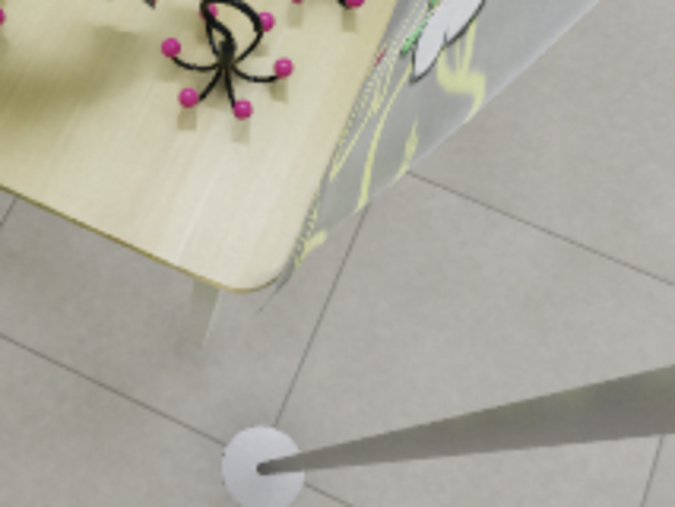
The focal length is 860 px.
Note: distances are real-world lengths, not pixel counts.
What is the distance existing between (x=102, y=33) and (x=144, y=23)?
0.143ft

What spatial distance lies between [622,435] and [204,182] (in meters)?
0.543

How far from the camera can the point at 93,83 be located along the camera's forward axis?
0.823 meters

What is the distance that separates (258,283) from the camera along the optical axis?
2.635 ft

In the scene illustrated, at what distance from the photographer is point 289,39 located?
87.6 cm

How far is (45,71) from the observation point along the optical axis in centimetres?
81.6

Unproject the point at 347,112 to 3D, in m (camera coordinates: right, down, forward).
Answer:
(0.006, -0.140, 0.866)

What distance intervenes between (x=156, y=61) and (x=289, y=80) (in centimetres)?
13.5

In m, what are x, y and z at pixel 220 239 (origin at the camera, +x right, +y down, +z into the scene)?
(-0.112, -0.013, 0.807)

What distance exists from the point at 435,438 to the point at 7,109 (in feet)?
1.722

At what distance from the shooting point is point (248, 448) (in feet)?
4.836

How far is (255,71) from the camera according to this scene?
2.819ft

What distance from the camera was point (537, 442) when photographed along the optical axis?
1.346ft

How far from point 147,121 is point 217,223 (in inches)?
4.90

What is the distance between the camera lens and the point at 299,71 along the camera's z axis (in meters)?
0.868

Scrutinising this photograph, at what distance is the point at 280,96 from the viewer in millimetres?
857

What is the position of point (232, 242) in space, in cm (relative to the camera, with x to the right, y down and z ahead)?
(-10.0, -1.0, 80.9)
